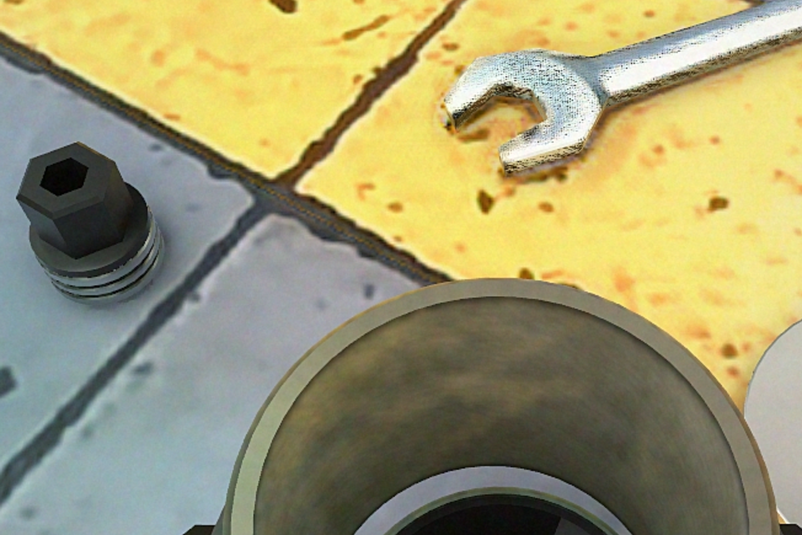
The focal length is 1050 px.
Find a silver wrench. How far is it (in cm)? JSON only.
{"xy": [543, 71], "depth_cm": 32.9}
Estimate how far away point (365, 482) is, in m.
0.18
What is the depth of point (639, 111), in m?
0.33
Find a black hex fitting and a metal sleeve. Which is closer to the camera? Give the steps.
Black hex fitting: at (81, 228), depth ≈ 27.0 cm
Metal sleeve: at (380, 412), depth ≈ 16.5 cm
Comparison: 16.5 < 27.0
Closer to the camera: metal sleeve
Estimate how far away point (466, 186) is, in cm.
31.4
